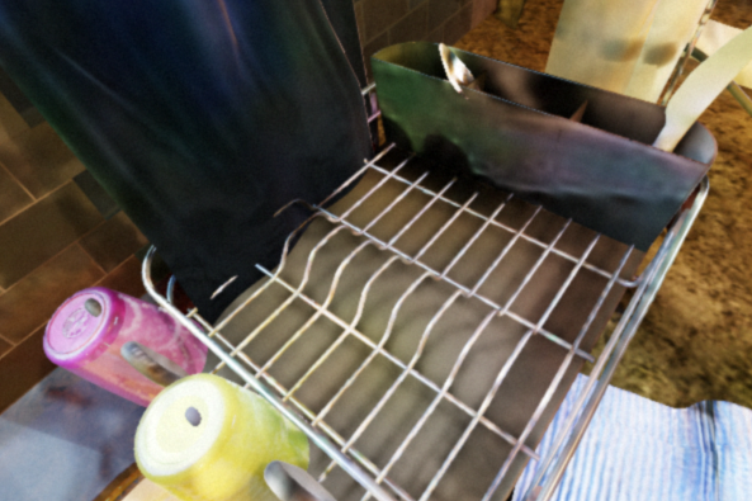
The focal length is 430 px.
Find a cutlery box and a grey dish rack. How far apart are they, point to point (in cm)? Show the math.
Cutlery box: at (525, 126), depth ≈ 36.5 cm
Grey dish rack: at (485, 334), depth ≈ 36.5 cm
Gap across the image ≈ 18.1 cm
Depth gap = 36.5 − 36.5 = 0.0 cm
Distance = √(gap across the image² + depth gap²) = √(18.1² + 0.0²) = 18.1 cm
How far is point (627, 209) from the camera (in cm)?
36.1
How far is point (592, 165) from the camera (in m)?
0.351
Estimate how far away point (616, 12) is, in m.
0.421
